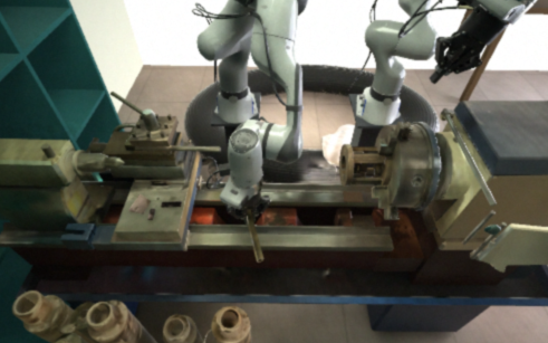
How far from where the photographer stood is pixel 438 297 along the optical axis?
1176 mm

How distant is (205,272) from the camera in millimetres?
1278

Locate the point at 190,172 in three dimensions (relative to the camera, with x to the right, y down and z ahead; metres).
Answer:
(-0.288, 0.004, 1.121)

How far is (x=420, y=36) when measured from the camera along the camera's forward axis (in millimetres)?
1086

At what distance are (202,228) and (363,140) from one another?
0.83 meters

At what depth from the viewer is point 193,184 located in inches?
44.72

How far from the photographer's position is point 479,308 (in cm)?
138.0

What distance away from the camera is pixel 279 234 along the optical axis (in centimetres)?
107.1

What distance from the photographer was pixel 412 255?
44.96 inches

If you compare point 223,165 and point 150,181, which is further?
point 150,181

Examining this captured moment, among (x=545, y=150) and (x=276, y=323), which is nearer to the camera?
(x=545, y=150)

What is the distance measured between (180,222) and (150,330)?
0.94 meters

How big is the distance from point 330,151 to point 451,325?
1.13 meters

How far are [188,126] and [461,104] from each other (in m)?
1.90

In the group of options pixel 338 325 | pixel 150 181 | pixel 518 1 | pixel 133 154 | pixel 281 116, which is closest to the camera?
pixel 518 1

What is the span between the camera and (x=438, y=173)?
82.2cm

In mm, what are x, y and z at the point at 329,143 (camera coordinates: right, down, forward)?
(369, -185, 2157)
